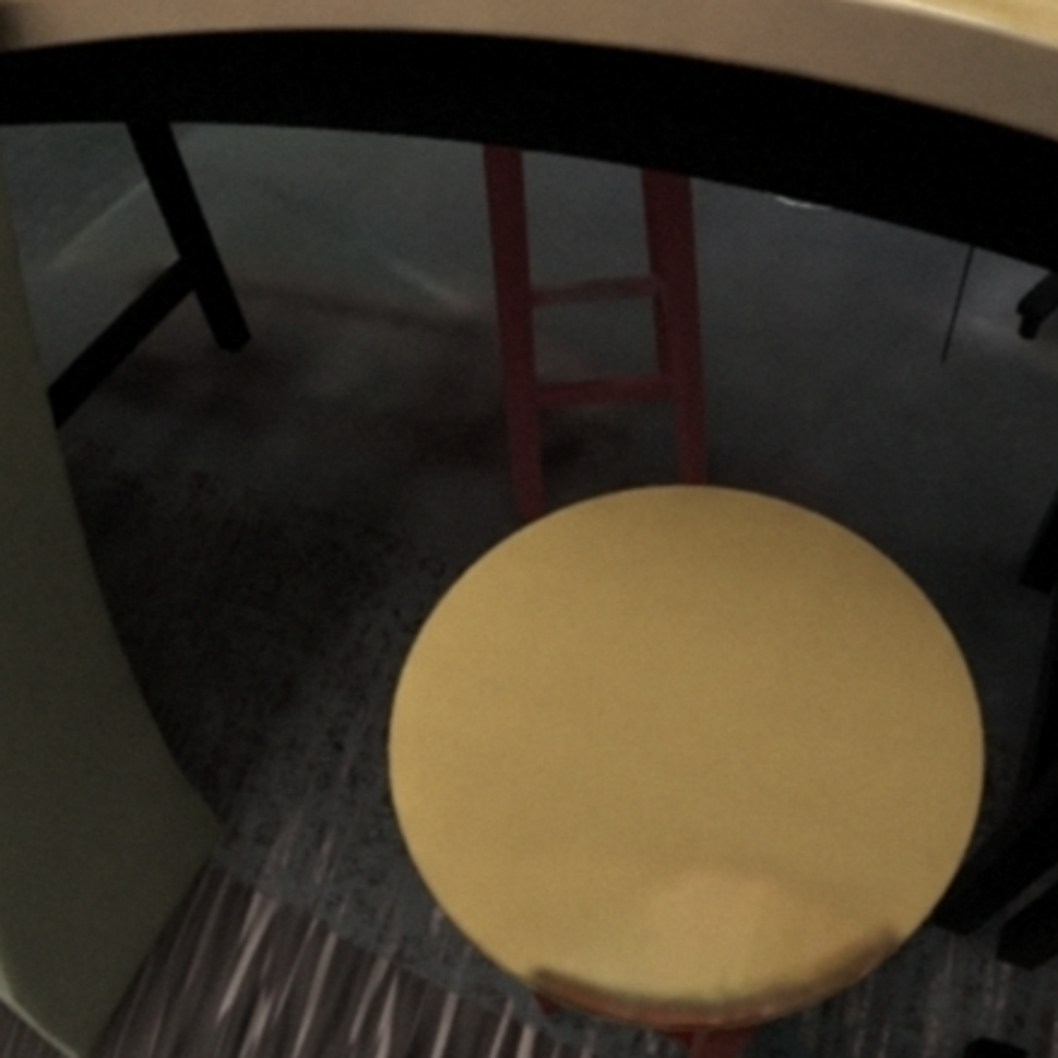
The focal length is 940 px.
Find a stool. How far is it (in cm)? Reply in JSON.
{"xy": [508, 246], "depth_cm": 98.4}
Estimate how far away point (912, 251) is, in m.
1.649
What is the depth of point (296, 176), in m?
2.006
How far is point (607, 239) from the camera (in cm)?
172.6
